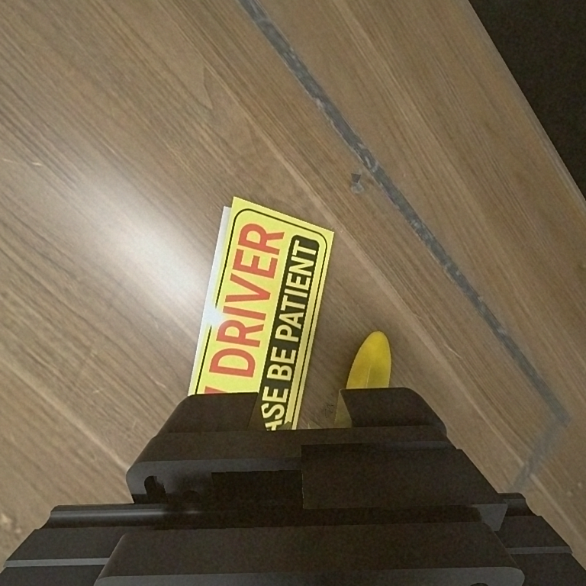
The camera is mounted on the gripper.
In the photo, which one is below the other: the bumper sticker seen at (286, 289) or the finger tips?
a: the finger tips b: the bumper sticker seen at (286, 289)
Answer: a
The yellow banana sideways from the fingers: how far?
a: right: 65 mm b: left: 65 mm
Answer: a
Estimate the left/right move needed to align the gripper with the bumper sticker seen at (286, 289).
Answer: left: 11 mm
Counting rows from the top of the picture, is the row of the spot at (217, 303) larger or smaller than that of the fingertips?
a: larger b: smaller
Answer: b
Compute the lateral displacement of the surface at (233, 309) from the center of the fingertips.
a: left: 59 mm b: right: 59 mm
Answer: a
